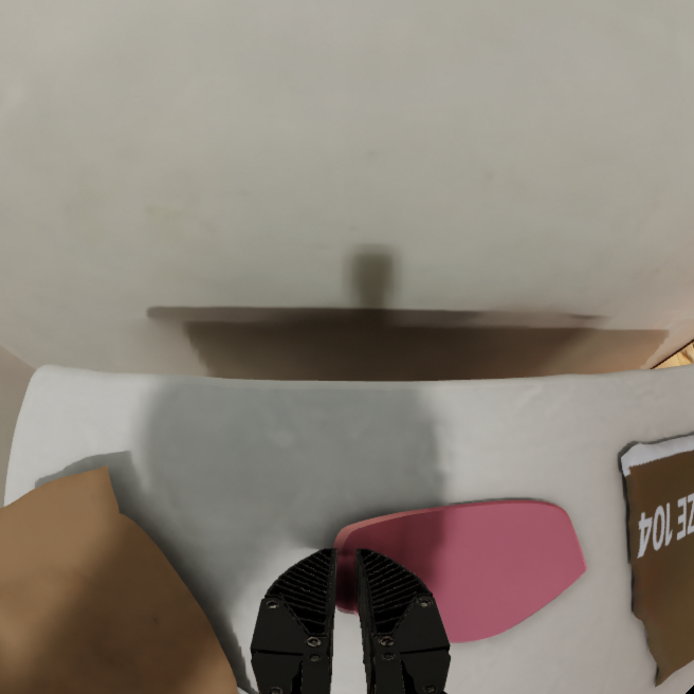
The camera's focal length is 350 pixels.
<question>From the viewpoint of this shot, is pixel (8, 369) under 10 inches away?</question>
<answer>no</answer>
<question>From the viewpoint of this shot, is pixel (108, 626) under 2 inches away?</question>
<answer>no</answer>
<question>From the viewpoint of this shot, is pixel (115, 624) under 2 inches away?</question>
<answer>no</answer>
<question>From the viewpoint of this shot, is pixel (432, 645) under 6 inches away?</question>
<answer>yes</answer>
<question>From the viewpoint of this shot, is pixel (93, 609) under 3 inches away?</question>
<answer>no</answer>
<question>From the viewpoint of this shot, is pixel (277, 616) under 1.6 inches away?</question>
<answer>no</answer>
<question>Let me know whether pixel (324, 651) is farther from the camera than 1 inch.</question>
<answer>yes</answer>
